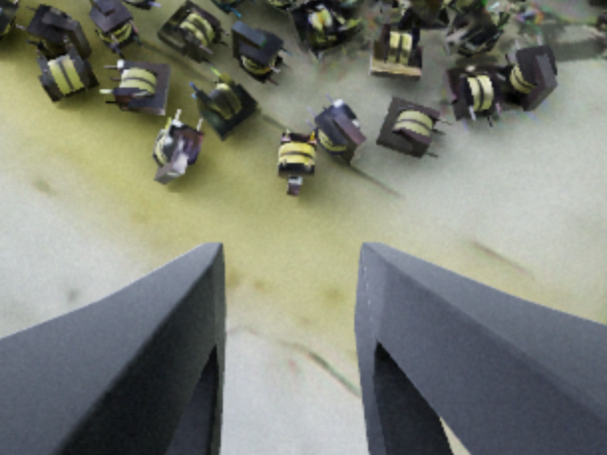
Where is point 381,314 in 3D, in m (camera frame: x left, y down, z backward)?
(-0.008, 0.010, -0.066)

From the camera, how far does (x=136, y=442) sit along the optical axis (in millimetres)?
33

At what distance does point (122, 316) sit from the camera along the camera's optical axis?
41 millimetres

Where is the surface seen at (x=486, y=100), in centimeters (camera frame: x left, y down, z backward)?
(-5.4, -3.8, -17.9)

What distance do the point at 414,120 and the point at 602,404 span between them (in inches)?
5.95

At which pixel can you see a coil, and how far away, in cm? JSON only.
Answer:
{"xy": [299, 150], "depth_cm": 16.3}

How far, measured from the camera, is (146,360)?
34 mm

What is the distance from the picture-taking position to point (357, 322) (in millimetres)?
83

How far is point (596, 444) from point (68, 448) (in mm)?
23

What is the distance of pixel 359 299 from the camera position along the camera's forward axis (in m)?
0.081

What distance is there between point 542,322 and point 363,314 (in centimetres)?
3.8

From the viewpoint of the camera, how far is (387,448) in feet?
0.215

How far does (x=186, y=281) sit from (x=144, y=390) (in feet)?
0.063

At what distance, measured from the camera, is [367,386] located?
0.246 ft

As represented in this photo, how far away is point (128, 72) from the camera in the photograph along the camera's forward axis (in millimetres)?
170
